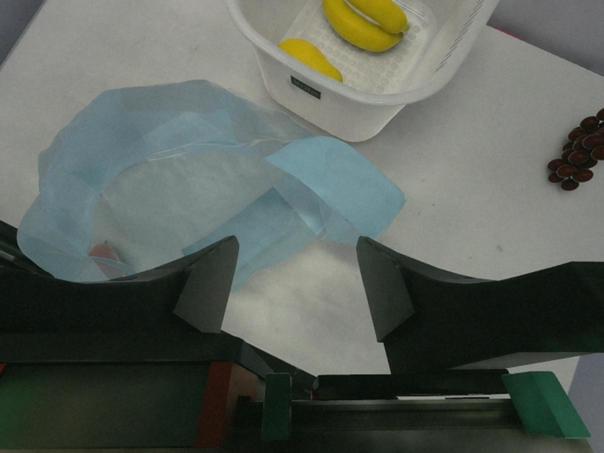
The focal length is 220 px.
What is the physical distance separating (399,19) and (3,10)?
27.68 inches

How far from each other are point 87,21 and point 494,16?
2.449ft

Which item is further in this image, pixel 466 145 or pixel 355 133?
pixel 466 145

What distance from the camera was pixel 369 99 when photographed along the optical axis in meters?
0.243

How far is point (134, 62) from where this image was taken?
399 millimetres

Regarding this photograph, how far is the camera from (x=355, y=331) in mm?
360

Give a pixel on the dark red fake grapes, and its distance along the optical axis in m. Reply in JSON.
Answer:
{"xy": [587, 138], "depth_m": 0.331}

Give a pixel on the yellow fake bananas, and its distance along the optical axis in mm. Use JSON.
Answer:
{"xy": [340, 21], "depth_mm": 373}

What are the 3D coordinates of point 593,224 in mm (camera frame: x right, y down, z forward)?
(502, -3, 383)

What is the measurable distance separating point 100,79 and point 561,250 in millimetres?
853

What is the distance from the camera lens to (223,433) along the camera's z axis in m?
0.024

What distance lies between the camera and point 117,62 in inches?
15.70

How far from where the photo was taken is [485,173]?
0.389m

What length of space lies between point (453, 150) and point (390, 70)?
182mm

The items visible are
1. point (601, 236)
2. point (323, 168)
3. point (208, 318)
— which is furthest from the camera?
point (601, 236)

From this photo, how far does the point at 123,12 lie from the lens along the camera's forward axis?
40.8cm

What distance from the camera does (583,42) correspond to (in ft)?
1.285

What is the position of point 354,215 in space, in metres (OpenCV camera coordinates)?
(0.051, -0.011, 0.216)

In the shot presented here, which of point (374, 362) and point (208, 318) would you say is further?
point (374, 362)
